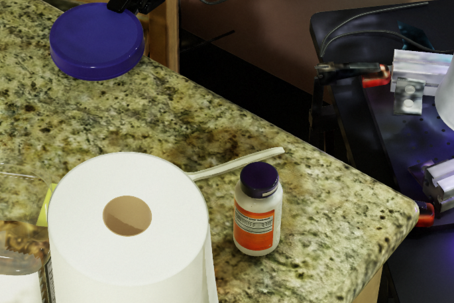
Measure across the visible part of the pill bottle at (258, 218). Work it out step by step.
True size ≈ 4.9 cm
Opposite edges: (234, 217), (280, 219)
Size in pixels = √((280 − 234)² + (219 − 217)²) = 46 px
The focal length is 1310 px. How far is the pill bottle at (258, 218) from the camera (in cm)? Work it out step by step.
Depth = focal length × true size / size in pixels = 1310 × 4.9 / 46 = 139.5 cm
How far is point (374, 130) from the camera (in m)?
1.853
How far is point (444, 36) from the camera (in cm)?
199.5
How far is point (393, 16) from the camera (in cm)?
202.2
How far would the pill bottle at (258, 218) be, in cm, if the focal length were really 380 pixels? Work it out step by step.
Depth = focal length × true size / size in pixels = 380 × 4.9 / 46 = 40.5 cm
